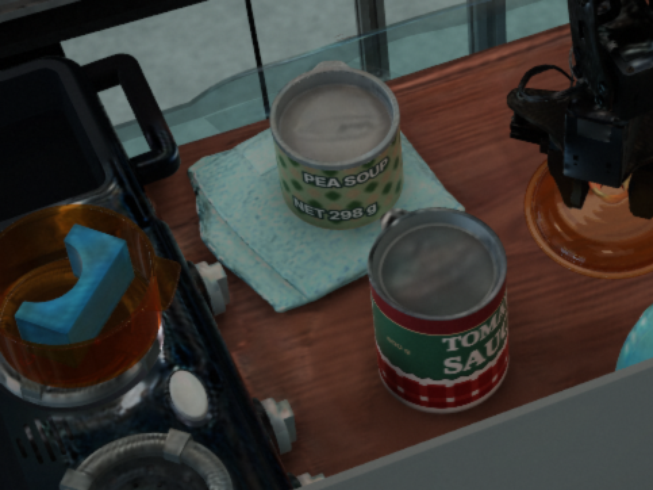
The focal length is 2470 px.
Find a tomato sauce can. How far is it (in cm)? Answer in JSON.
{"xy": [469, 344], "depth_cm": 121.0}
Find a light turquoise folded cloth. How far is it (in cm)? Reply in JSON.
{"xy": [225, 194], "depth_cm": 132.6}
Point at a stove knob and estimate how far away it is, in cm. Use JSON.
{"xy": [287, 429], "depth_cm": 122.1}
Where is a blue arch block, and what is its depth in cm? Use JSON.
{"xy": [98, 274], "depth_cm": 120.3}
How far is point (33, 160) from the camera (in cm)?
133.7
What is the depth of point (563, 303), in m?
1.29
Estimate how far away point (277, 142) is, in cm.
127.6
